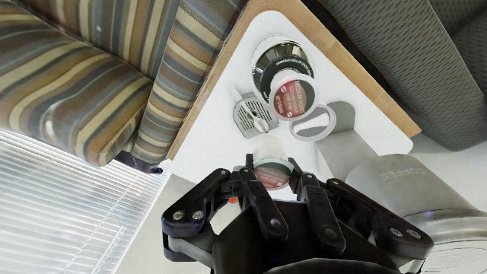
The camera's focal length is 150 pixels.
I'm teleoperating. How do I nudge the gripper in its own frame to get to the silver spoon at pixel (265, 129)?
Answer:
2.6cm right, 1.9cm down and 23.8cm forward
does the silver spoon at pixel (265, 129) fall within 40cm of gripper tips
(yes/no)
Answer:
yes
